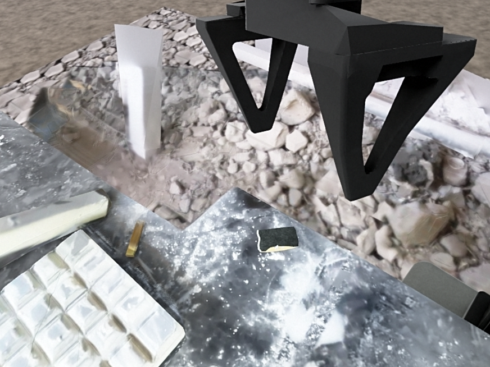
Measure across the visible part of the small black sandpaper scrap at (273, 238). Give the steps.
True span ≈ 4.2 cm
Endpoints: (258, 241), (297, 236)
Span in the image = sqrt((297 - 258)^2 + (241 - 236)^2) = 39 px
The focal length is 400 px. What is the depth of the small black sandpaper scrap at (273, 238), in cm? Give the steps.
Distance from the camera = focal length * true span / span in the image = 400 * 4.2 / 39 = 43.1 cm
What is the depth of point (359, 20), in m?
0.131
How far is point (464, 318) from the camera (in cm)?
92.0
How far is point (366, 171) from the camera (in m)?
0.180
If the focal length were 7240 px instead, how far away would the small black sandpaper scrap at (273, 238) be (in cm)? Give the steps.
Distance from the camera = focal length * true span / span in the image = 7240 * 4.2 / 39 = 779.7 cm
